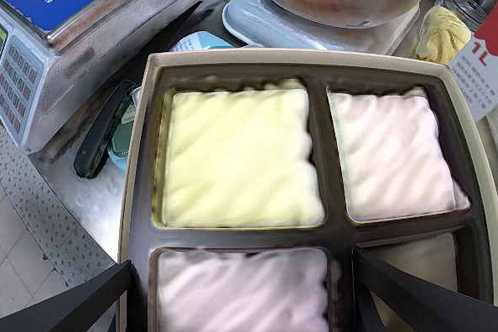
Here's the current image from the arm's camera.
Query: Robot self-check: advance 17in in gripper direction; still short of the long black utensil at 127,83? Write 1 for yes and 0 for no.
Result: 0
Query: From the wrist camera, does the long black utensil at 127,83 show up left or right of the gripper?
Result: From what I can see, left.
